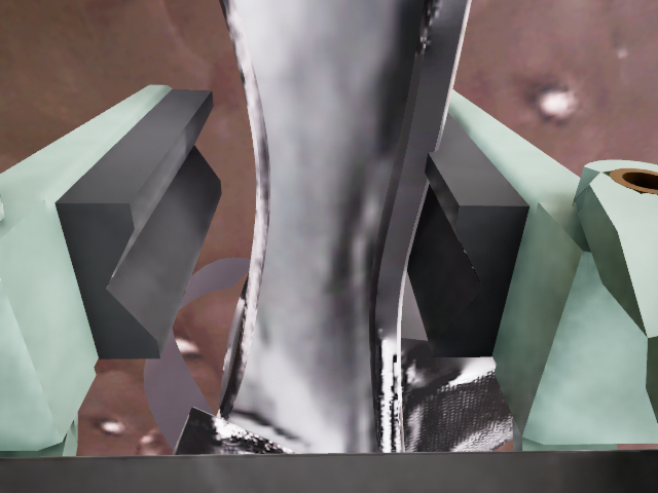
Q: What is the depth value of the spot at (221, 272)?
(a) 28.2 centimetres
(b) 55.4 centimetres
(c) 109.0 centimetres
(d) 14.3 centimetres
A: (d) 14.3 centimetres
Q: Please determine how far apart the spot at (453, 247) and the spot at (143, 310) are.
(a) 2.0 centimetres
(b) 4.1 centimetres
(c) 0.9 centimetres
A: (b) 4.1 centimetres
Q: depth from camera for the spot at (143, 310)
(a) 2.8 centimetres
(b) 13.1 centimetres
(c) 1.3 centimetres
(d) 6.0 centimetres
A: (d) 6.0 centimetres
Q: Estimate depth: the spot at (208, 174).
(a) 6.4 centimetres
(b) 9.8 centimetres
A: (b) 9.8 centimetres
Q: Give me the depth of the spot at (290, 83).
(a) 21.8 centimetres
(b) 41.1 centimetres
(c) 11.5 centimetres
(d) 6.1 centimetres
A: (d) 6.1 centimetres
